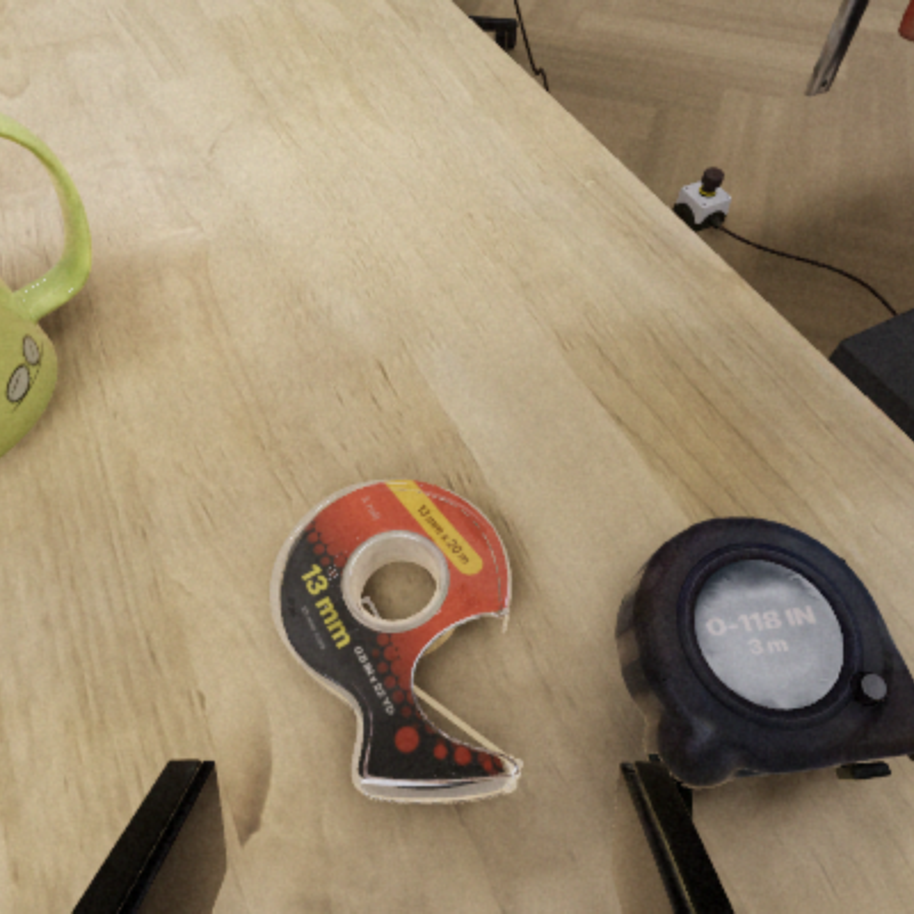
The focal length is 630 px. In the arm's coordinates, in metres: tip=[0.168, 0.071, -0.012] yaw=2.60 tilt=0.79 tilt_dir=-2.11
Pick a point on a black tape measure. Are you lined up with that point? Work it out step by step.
Black tape measure: at (752, 654)
Where the gripper would land if it went straight down: (434, 804)
Offset right in the image ≈ 0.074 m
Offset up in the image ≈ 0.029 m
Image right, in the arm's axes = (cos(yaw), sin(yaw)) = (cos(2.60), sin(2.60)) = (-0.857, 0.516)
Image up, in the arm's axes = (-sin(yaw), cos(yaw)) = (-0.516, -0.857)
Move = offset right * image right + offset up * image up = 0.074 * (-0.857, 0.516) + 0.029 * (-0.516, -0.857) = (-0.078, 0.013) m
Target = tip + move = (0.168, 0.071) + (-0.078, 0.013) = (0.090, 0.084) m
Length of the move = sqrt((-0.078)^2 + 0.013^2) = 0.079 m
Lined up (within 0.02 m)? 0.079 >= 0.02, so no
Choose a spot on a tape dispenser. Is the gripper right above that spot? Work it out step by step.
Tape dispenser: at (458, 549)
Where the gripper would land if it went straight down: (434, 804)
Offset right in the image ≈ 0.005 m
Offset up in the image ≈ 0.063 m
Image right, in the arm's axes = (cos(yaw), sin(yaw)) = (cos(2.60), sin(2.60)) = (-0.857, 0.516)
Image up, in the arm's axes = (-sin(yaw), cos(yaw)) = (-0.516, -0.857)
Move = offset right * image right + offset up * image up = 0.005 * (-0.857, 0.516) + 0.063 * (-0.516, -0.857) = (-0.037, -0.051) m
Target = tip + move = (0.168, 0.071) + (-0.037, -0.051) = (0.131, 0.020) m
Length of the move = sqrt((-0.037)^2 + (-0.051)^2) = 0.063 m
Lined up (within 0.02 m)? 0.063 >= 0.02, so no
